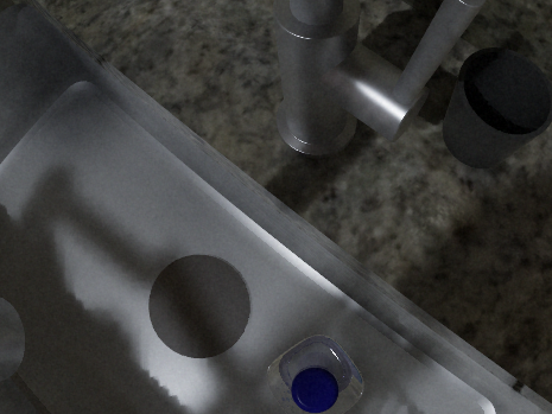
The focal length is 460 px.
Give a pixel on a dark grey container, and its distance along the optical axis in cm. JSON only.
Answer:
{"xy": [500, 104], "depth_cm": 26.2}

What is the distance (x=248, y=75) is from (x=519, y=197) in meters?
0.192

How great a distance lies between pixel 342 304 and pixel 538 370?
0.245 meters

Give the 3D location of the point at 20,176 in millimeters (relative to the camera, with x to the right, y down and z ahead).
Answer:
(-333, -36, 532)

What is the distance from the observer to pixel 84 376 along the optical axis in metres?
0.457

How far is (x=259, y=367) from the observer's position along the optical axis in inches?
17.60

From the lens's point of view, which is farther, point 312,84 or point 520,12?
point 520,12

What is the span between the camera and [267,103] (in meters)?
0.286

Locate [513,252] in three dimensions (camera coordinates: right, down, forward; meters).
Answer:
(0.141, 0.029, 0.246)

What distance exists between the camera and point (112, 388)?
0.451 meters

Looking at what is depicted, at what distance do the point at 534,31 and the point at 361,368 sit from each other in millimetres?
347

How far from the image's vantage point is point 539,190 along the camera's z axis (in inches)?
10.03

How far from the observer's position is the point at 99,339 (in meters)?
0.467

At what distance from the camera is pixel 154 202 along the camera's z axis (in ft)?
1.660

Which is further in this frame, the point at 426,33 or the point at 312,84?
the point at 312,84

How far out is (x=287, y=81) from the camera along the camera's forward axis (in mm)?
213

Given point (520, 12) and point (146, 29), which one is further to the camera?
point (146, 29)

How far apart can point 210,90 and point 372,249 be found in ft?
0.477
